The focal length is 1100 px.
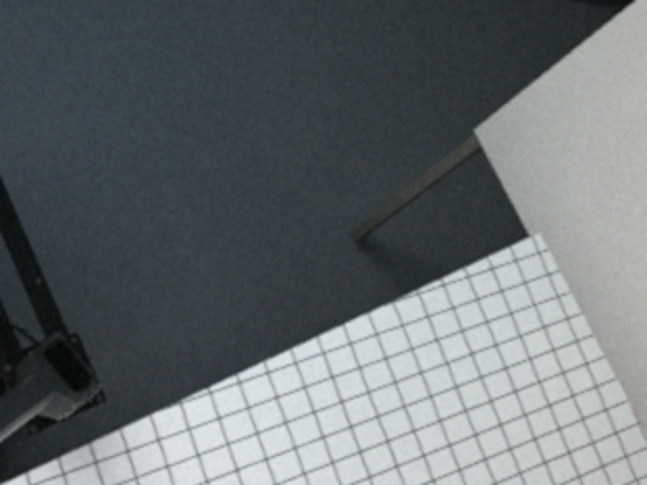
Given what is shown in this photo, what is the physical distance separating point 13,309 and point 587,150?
1272 millimetres

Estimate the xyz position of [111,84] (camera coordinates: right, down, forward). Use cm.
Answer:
(-50.1, -37.3, 255.9)

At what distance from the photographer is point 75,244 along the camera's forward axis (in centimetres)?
243.3

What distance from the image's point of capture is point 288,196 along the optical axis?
8.625 feet

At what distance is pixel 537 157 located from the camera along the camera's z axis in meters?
1.859

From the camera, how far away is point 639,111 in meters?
1.610

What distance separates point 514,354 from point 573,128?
0.388m

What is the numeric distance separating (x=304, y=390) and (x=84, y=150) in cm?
102.4

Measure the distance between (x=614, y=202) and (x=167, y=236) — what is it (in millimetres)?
1115

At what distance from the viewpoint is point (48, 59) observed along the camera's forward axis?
8.285 feet

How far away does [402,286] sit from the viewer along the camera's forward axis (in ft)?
8.738

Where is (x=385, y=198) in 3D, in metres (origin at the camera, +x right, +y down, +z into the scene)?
(0.152, -0.108, 2.711)

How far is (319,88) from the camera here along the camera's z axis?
2.734m

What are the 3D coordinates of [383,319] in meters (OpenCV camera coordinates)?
(0.096, 0.123, 1.803)

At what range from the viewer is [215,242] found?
2540 millimetres

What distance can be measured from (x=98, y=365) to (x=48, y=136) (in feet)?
1.756

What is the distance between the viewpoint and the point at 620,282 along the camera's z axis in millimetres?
1800
